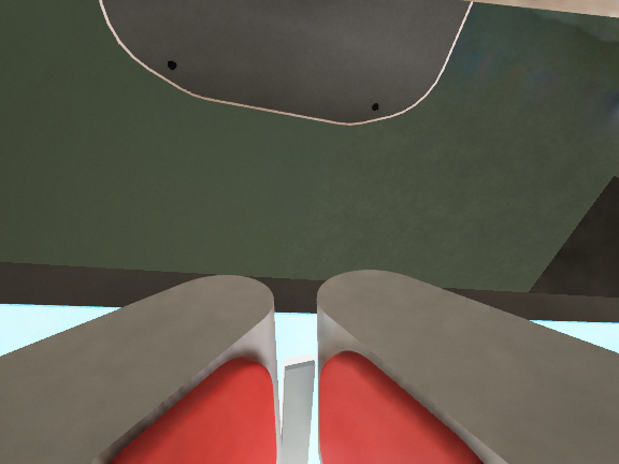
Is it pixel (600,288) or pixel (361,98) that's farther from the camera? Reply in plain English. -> Of the pair pixel (600,288) and pixel (361,98), the one farther out is pixel (600,288).
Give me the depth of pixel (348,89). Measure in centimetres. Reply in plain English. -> From the viewpoint of this photo, pixel (348,89) is 57.8 cm away.
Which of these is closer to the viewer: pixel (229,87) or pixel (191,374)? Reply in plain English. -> Of pixel (229,87) and pixel (191,374), the one in front from the camera's view is pixel (191,374).
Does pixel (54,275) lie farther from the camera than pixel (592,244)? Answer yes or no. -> No
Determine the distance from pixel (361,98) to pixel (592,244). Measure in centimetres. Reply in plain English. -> Between pixel (361,98) and pixel (592,244), the distance is 103.4 cm.
